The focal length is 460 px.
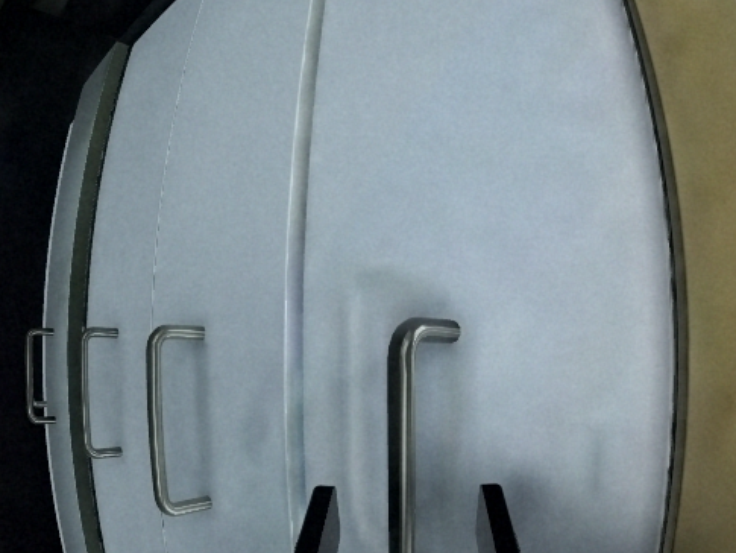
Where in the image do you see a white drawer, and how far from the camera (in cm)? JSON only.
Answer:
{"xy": [140, 169], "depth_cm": 34.9}

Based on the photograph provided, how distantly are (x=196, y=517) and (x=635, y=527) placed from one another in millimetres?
246

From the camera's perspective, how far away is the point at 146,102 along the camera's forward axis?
0.371m

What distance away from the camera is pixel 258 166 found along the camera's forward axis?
0.763ft

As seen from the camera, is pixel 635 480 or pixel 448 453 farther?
pixel 448 453

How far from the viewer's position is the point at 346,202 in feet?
0.650

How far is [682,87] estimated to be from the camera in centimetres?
11.1

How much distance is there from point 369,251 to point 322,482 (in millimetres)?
104

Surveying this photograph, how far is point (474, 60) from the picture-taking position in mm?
166

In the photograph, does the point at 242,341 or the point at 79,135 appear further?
the point at 79,135

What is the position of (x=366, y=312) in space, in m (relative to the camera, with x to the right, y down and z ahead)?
(-0.001, 0.014, 0.184)

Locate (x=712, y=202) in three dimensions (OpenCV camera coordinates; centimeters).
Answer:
(9.8, -2.3, 10.4)

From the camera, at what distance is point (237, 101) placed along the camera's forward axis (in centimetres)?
25.9

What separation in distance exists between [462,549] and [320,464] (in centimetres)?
7.5

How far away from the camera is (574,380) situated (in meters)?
0.129

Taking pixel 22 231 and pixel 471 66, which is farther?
pixel 22 231

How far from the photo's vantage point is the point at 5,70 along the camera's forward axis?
23.55 inches
